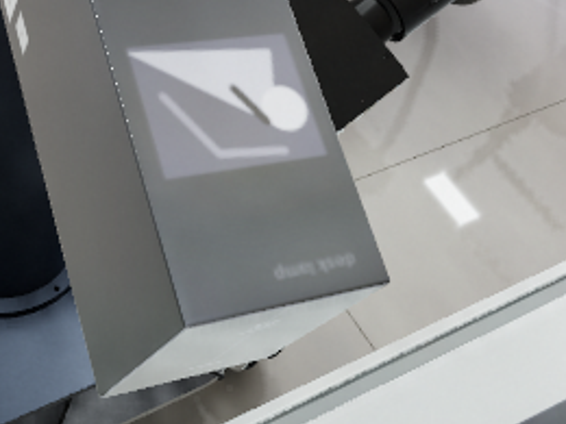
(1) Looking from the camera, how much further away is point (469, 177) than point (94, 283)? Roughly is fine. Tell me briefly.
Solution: By about 1.3 meters.
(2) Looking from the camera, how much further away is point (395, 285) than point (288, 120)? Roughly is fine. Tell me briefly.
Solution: By about 1.2 meters.
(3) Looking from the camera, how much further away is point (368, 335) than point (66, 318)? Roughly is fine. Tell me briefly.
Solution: By about 0.4 meters.
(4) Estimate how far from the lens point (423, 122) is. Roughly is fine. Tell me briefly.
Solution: 1.7 meters.
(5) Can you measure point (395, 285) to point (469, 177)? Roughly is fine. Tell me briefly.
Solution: That's roughly 0.3 meters.
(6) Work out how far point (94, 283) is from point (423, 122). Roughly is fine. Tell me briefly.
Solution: About 1.4 meters.
